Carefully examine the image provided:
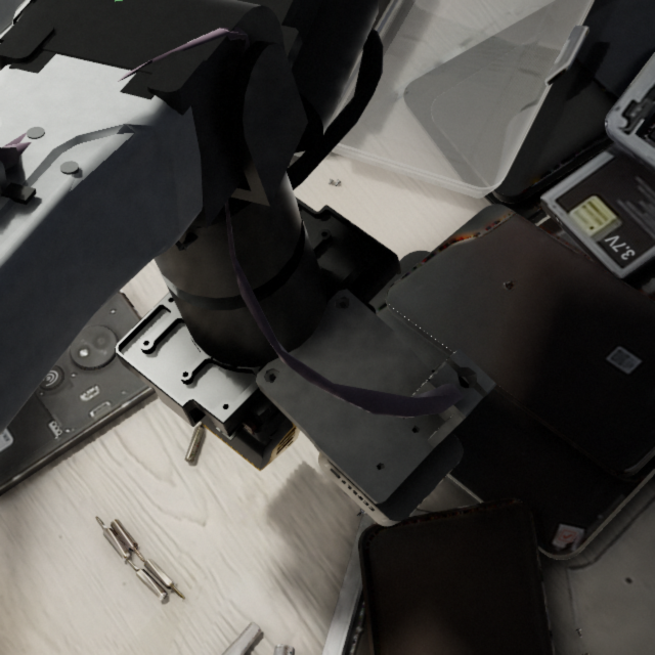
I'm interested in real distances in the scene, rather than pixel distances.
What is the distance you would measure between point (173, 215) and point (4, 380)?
88 mm

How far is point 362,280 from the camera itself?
2.478 feet

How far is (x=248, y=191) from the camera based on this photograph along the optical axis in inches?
24.88

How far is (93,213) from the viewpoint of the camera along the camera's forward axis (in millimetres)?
548

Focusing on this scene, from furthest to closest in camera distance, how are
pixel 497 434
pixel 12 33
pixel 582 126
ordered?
pixel 582 126
pixel 497 434
pixel 12 33

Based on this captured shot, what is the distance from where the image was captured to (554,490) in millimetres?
817

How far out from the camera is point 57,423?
0.88 metres

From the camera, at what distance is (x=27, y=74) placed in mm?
577

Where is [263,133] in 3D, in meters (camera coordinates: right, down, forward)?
(-0.021, -0.062, 0.615)

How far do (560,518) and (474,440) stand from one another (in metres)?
0.05

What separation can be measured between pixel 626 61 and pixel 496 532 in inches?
9.63

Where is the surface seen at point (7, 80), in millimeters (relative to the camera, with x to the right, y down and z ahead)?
(-96, -74, 575)

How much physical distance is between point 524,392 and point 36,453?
0.737ft

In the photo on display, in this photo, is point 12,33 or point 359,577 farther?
point 359,577

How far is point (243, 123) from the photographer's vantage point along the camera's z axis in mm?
597

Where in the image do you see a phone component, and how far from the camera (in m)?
(600,192), 0.874 m

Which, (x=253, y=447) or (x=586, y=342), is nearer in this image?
(x=253, y=447)

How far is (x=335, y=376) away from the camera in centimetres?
72.8
